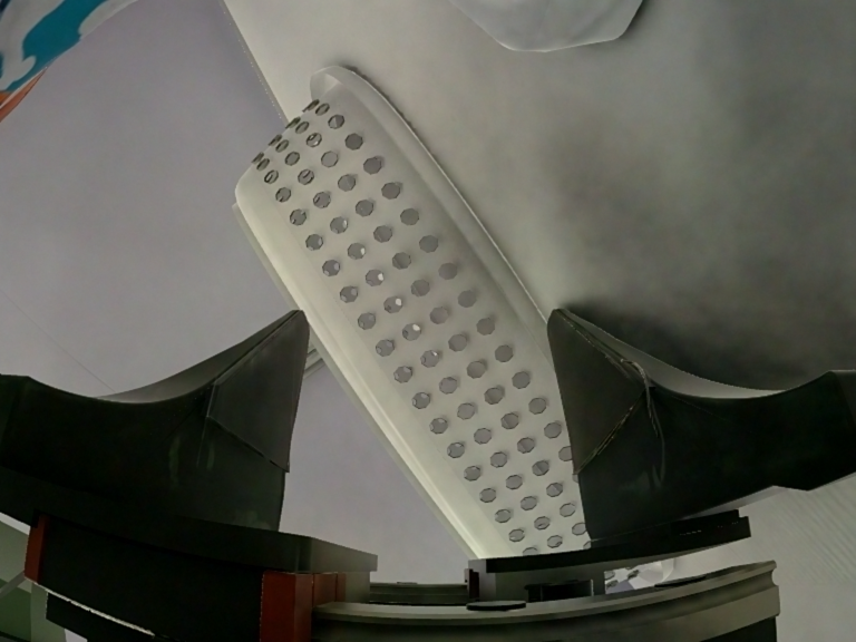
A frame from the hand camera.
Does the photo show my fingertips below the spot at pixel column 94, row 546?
no
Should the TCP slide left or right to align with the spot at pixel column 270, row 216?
left
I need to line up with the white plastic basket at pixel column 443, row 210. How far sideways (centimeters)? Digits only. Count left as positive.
-0.5
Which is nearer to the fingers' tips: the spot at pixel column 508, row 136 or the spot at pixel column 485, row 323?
spot at pixel column 508, row 136
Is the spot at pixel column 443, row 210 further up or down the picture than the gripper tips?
up
